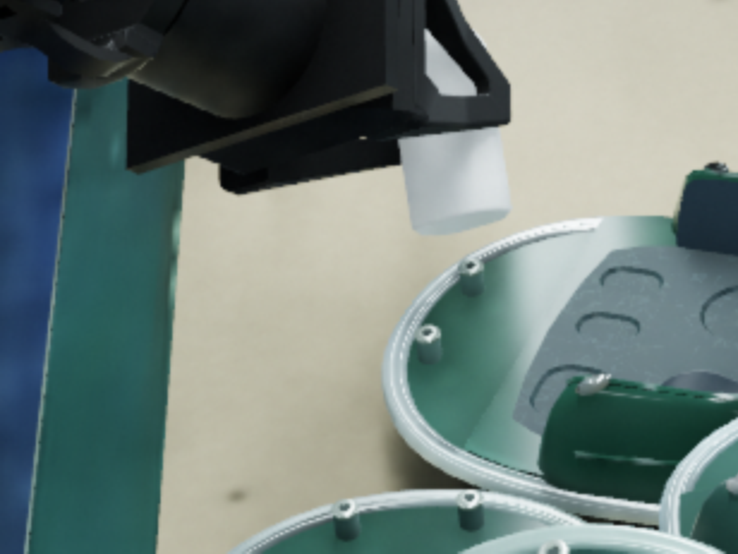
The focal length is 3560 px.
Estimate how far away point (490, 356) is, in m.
1.122
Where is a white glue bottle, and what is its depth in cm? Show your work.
Position in the image: (468, 178)
Edges: (405, 189), (505, 174)
Size in pixels = √((505 − 405)² + (189 − 174)²) = 101 px
Physical size ≈ 3.3 cm
Depth = focal length × physical size / size in pixels = 3560 × 3.3 / 101 = 116.3 cm
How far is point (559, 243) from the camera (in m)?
1.172
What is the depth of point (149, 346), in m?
1.192
